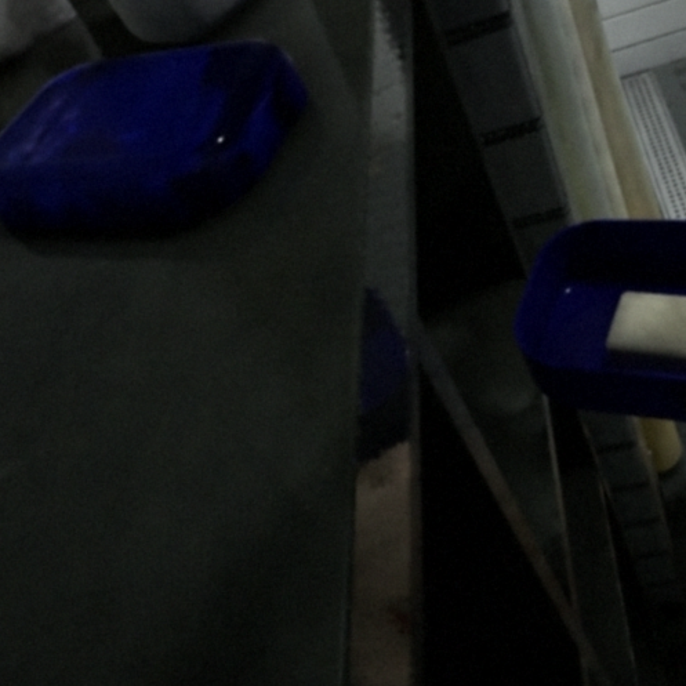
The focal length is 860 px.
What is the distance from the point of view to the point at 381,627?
0.164m

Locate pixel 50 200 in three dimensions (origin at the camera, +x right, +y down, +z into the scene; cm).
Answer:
(-8.8, -4.3, 26.1)

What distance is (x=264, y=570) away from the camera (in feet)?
0.534

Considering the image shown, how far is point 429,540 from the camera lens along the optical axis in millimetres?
341

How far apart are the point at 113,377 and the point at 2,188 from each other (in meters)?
0.092

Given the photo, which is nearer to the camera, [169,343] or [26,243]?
[169,343]

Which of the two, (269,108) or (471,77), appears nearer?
(269,108)

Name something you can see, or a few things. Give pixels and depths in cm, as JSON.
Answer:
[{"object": "blue soap box lid", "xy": [209, 155], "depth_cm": 23.3}]

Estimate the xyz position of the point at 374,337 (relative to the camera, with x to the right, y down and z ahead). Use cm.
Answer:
(0.8, -0.1, 20.1)

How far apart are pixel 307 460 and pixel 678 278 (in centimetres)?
19.2

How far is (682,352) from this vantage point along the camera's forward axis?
27.1 cm

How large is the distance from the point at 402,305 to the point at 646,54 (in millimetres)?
1615

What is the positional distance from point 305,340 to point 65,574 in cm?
6.9

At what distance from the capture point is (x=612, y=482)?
82.3 cm

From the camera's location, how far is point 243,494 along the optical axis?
17.6 cm

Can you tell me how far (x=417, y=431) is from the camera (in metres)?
0.237

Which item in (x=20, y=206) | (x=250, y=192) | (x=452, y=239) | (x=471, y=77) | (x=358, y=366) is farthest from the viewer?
(x=452, y=239)

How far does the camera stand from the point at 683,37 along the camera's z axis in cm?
159.8
